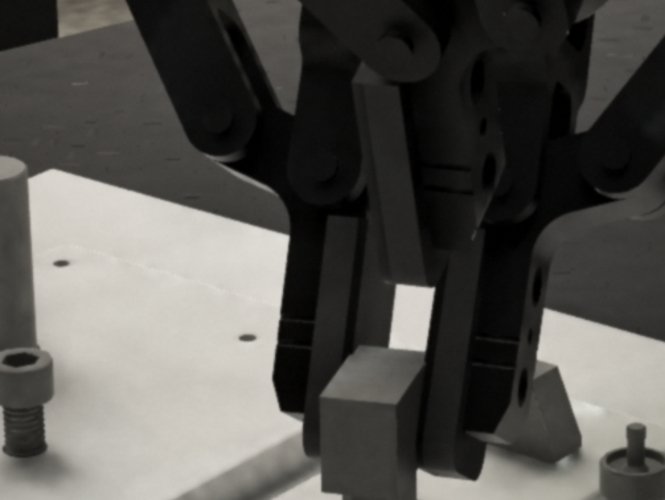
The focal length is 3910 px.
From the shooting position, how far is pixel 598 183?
1.968 ft

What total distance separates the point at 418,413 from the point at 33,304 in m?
0.237

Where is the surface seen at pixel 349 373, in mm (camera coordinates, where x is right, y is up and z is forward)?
(3, -19, 599)

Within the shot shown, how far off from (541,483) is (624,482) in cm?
4.3

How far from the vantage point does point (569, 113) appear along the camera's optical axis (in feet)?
2.044

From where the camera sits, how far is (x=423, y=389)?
1.976 feet

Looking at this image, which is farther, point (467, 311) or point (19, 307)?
point (19, 307)

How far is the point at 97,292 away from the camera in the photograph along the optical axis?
0.861 m

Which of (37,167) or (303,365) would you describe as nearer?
(303,365)

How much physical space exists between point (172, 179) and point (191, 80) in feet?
1.138

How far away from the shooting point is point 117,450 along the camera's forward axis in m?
0.784

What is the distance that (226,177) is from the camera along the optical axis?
964 millimetres

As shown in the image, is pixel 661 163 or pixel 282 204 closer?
pixel 661 163

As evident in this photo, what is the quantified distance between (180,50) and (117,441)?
183 millimetres

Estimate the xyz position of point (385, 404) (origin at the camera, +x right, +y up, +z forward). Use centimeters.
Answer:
(0.8, -2.3, 58.8)

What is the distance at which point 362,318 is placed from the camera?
61.0cm

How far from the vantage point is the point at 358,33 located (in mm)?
512
